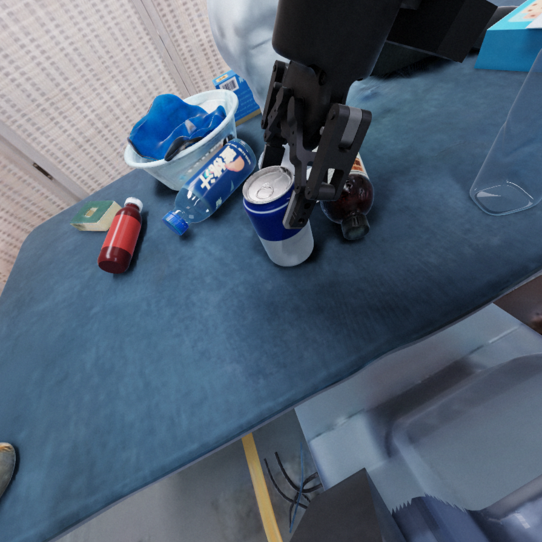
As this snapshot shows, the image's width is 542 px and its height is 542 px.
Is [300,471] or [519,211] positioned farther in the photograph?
[300,471]

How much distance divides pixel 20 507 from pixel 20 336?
278 millimetres

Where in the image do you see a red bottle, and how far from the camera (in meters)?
(111,261), 0.378 meters

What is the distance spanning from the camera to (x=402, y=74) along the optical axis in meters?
0.484

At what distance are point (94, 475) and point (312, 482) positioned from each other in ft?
2.578

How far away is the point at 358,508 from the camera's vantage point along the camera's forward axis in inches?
12.24

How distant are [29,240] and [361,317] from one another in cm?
84.5

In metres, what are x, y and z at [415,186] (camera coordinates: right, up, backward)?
(0.201, 0.117, -0.323)

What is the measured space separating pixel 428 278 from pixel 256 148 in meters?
0.427

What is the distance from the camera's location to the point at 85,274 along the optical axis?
44.6 centimetres

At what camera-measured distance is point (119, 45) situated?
1.928ft

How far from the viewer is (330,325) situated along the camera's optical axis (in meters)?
0.257

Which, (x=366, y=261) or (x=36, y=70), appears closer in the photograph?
(x=366, y=261)

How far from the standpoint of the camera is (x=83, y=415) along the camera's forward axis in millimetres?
286

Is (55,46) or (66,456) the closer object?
(66,456)

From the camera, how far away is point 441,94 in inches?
16.21

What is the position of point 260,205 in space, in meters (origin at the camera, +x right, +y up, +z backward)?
(-0.010, 0.064, -0.226)

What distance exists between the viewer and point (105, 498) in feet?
0.756
